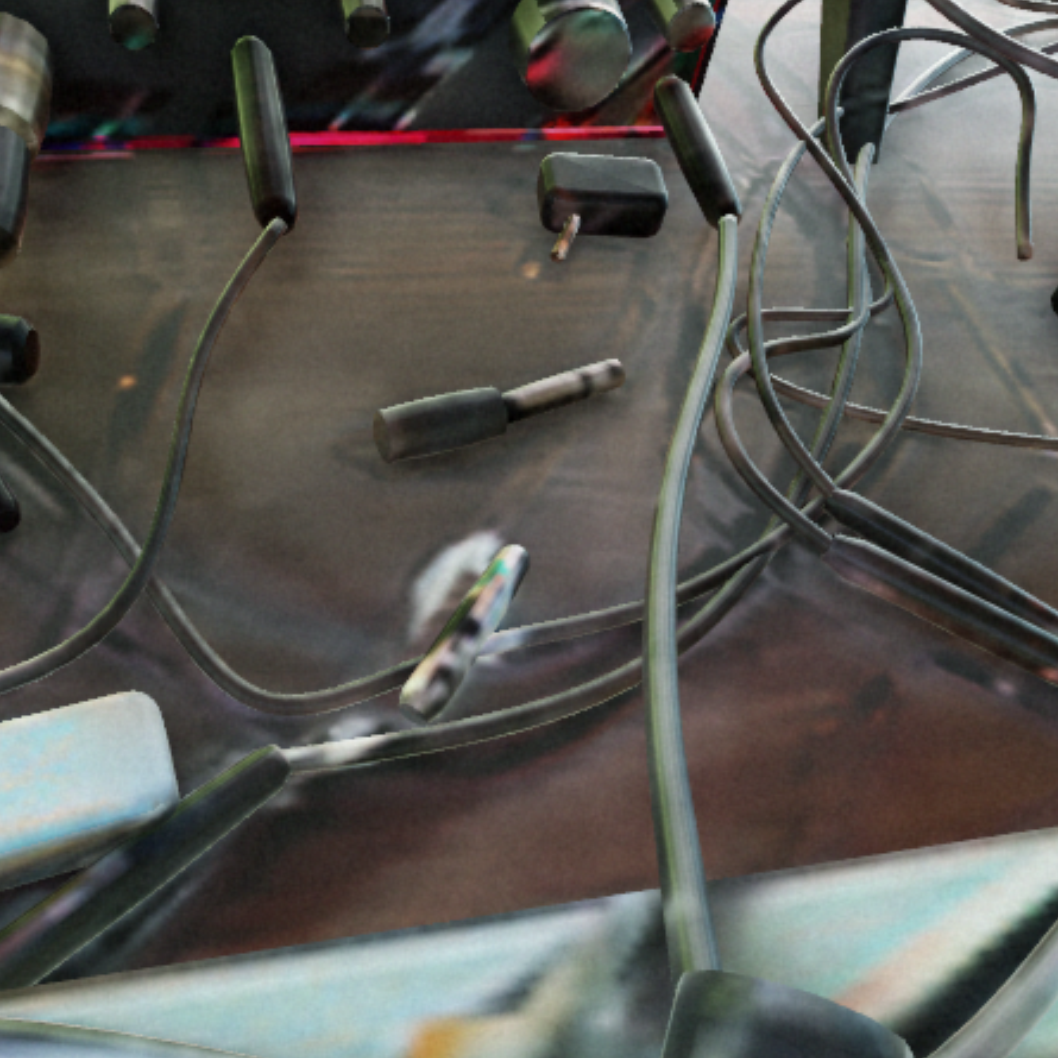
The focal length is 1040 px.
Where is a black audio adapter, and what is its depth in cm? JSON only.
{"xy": [597, 181], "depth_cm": 22.4}
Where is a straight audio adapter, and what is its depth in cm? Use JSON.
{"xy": [452, 419], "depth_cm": 18.0}
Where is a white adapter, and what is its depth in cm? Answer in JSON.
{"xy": [70, 757], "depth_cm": 13.2}
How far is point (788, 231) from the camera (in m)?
0.239
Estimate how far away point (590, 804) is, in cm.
15.0
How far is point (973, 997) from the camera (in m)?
0.083
